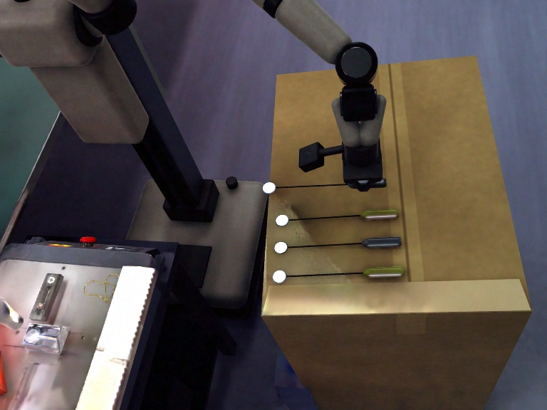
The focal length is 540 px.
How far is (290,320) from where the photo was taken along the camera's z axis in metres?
0.965

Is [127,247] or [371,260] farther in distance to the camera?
[127,247]

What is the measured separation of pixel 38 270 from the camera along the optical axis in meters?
1.157

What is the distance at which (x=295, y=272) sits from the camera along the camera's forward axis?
3.240ft

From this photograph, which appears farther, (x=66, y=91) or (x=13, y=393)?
(x=66, y=91)

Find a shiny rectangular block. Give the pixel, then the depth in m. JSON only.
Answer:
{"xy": [40, 340], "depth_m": 1.032}

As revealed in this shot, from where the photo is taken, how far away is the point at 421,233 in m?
0.987

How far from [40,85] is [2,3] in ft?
1.802

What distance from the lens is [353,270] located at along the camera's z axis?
97.0 centimetres

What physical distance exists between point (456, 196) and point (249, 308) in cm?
92.5

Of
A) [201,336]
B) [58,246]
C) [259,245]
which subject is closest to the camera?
[58,246]

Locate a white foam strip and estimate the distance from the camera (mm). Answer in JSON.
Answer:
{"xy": [120, 351], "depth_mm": 1001}

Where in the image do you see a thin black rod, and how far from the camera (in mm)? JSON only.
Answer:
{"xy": [271, 187], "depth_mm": 1039}

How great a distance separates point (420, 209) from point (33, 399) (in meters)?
0.802

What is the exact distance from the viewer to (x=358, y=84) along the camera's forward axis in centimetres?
81.8

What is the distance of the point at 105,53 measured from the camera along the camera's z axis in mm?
1141

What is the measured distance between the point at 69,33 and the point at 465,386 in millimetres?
1150

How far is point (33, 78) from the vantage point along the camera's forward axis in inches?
61.70

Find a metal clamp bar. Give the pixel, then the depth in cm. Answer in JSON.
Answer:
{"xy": [44, 310], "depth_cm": 107.1}

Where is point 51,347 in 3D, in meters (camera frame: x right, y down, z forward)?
(-0.420, 0.269, 1.021)

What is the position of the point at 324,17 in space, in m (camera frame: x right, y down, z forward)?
(0.078, -0.286, 0.822)
